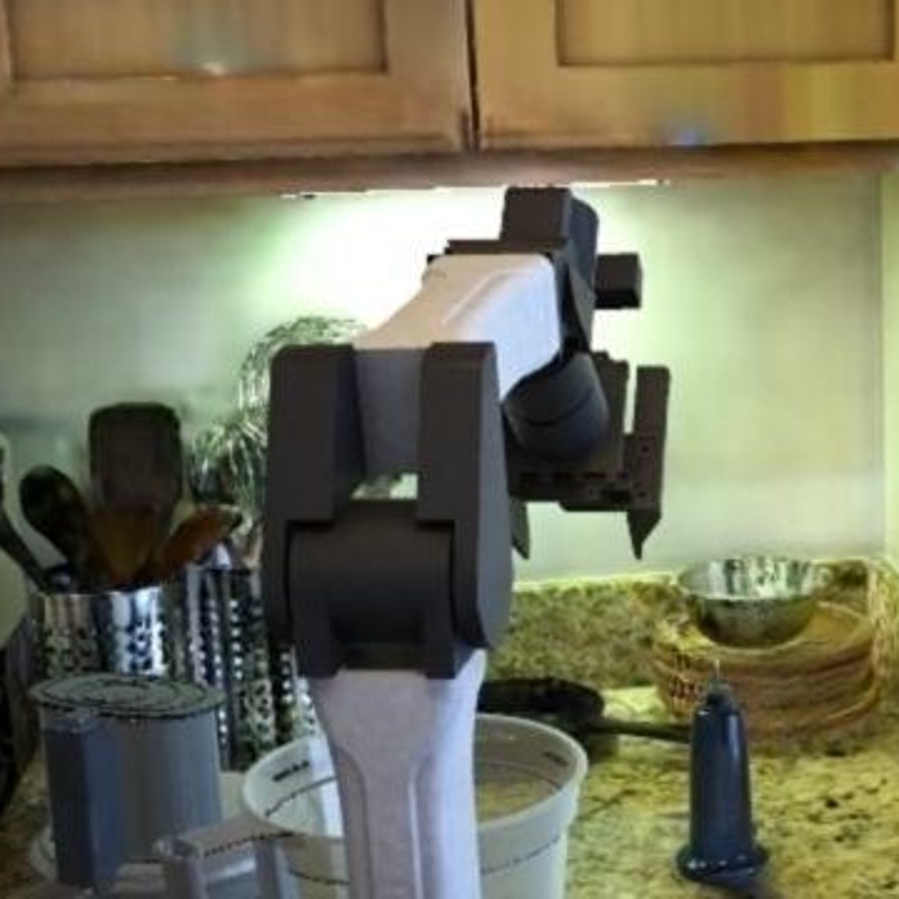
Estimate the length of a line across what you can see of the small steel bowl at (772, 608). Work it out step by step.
Actual size: about 11.2 cm
Opposite edges: (684, 603), (818, 603)
Apparent size = 818 - 684 = 134 px
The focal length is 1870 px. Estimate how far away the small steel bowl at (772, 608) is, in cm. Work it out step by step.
Distance from the camera = focal length * actual size / apparent size = 1870 * 11.2 / 134 = 156.3 cm
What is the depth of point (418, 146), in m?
1.298
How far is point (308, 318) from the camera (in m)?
1.615
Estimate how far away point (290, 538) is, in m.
0.758
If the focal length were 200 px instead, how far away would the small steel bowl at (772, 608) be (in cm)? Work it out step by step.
Distance from the camera = focal length * actual size / apparent size = 200 * 11.2 / 134 = 16.7 cm
